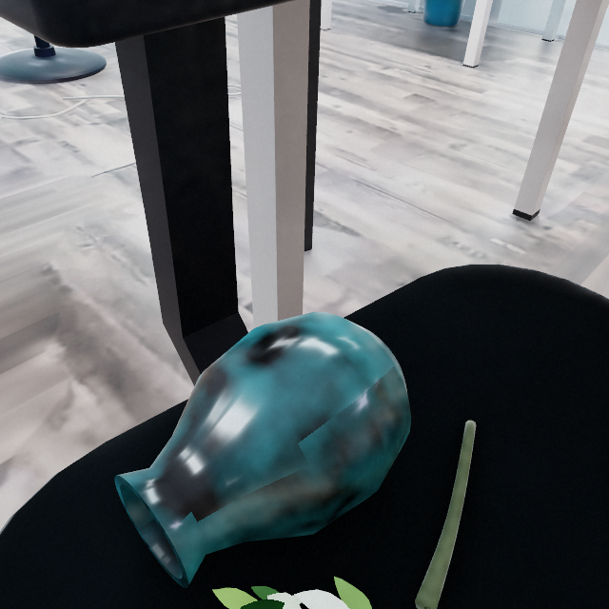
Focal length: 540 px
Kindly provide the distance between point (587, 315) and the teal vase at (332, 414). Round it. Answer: 27 centimetres.
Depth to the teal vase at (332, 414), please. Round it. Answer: 21 centimetres.
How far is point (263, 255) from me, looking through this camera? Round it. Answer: 66 centimetres.
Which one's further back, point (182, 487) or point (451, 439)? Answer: Point (451, 439).
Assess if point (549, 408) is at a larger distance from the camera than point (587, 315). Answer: No.
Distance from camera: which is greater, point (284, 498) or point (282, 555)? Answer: Point (282, 555).
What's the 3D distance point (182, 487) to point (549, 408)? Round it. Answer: 23 centimetres.
